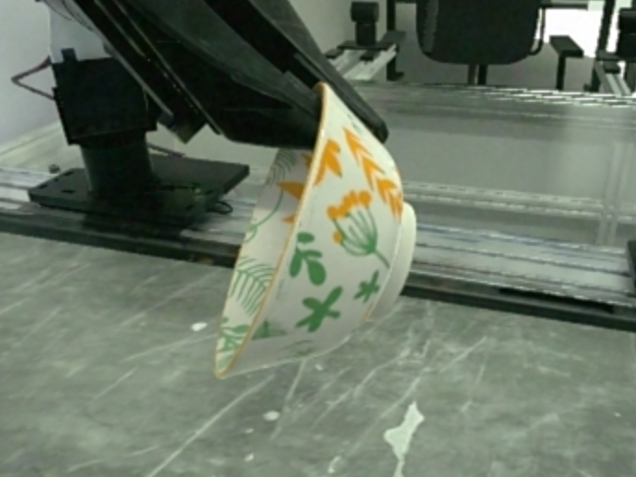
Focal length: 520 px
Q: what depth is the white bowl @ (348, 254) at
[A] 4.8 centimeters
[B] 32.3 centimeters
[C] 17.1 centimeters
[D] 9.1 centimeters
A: C
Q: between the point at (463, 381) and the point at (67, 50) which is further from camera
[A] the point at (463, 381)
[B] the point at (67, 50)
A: B
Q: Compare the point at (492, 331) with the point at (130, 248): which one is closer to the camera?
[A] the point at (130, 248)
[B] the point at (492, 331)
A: B
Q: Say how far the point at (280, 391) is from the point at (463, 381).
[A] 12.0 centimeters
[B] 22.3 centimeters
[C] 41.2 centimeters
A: A
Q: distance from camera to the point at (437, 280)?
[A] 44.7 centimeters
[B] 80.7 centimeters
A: A
